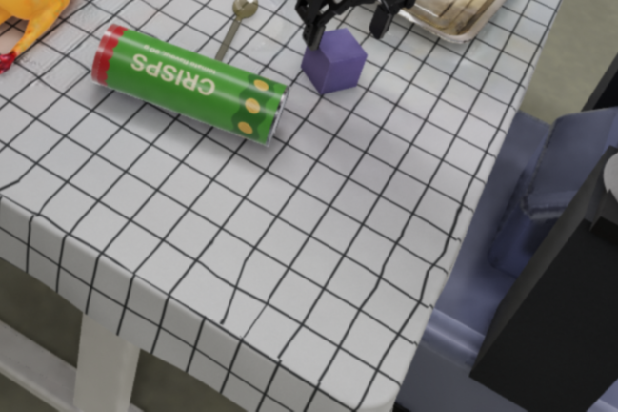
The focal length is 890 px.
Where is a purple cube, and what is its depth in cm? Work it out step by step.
Position in the image: (342, 48)
Endpoints: (310, 81), (359, 44)
Size in the image = sqrt((359 - 310)^2 + (81 - 44)^2) = 61 px
Actual size: about 7.2 cm
Depth = focal length * actual size / size in the image = 890 * 7.2 / 61 = 105.0 cm
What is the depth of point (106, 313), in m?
0.866
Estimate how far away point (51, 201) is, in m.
0.867
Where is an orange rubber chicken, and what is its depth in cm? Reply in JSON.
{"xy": [35, 2], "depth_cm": 101.1}
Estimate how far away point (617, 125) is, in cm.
127.5
